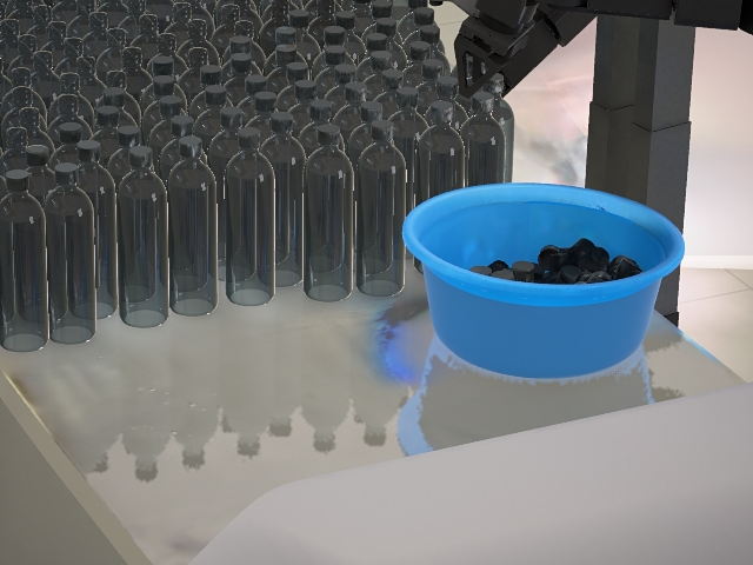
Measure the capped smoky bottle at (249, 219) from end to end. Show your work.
Real span ≈ 20.3 cm
Opposite edges: (249, 148), (249, 306)
Apparent span = 306 − 148 = 158 px
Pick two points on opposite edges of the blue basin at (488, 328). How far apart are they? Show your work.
Real span ≈ 28.4 cm
Opposite edges: (425, 280), (660, 280)
Apparent span = 660 − 425 = 235 px
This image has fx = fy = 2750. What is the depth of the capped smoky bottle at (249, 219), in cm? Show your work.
Distance from the camera = focal length × real span / apparent span = 2750 × 20.3 / 158 = 353.3 cm
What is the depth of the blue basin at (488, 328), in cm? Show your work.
Distance from the camera = focal length × real span / apparent span = 2750 × 28.4 / 235 = 332.3 cm
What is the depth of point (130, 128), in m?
3.38
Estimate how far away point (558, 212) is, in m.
3.47
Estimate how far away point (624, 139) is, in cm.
402.6
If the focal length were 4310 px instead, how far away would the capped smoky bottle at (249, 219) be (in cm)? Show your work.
Distance from the camera = focal length × real span / apparent span = 4310 × 20.3 / 158 = 553.8 cm
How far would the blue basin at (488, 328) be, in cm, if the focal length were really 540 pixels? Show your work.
Distance from the camera = focal length × real span / apparent span = 540 × 28.4 / 235 = 65.3 cm
